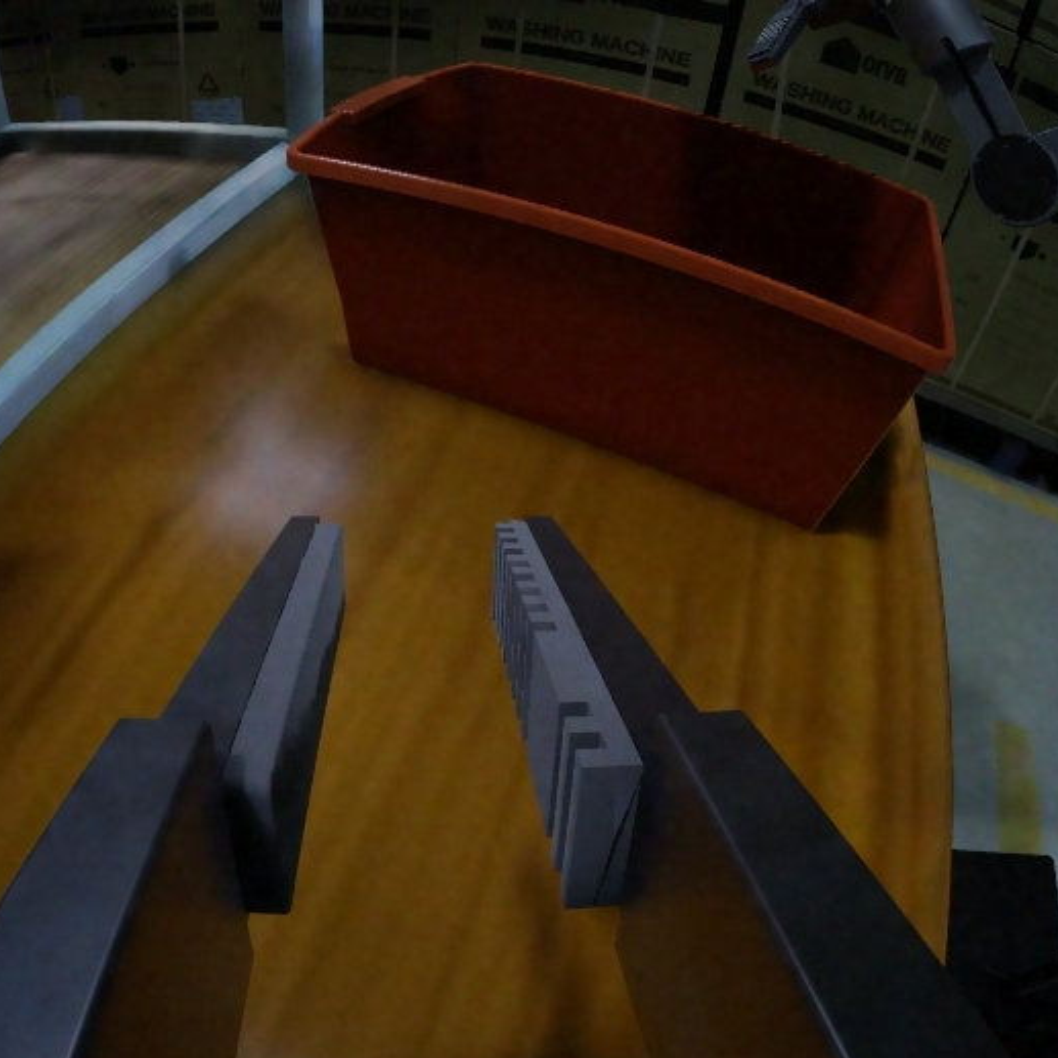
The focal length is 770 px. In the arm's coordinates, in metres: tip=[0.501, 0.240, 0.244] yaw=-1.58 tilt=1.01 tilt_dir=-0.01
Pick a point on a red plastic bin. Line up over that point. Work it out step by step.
Red plastic bin: at (784, 310)
Where the gripper would land: (417, 922)
Offset right in the picture ≈ 0.150 m
Offset up in the picture ≈ 0.198 m
Picture right, in the arm's axes = (cos(yaw), sin(yaw)) = (cos(-1.58), sin(-1.58)) = (-0.009, -1.000)
Picture up, in the arm's axes = (-sin(yaw), cos(yaw)) = (1.000, -0.009)
Move = offset right × picture right + offset up × picture up = 0.150 × (-0.009, -1.000) + 0.198 × (1.000, -0.009) = (0.197, -0.152) m
Target = tip + move = (0.501, 0.240) + (0.197, -0.152) = (0.698, 0.088) m
Length of the move = √(0.197² + (-0.152)²) = 0.249 m
Lined up before moving (within 0.02 m)? 0.249 ≥ 0.02, so no
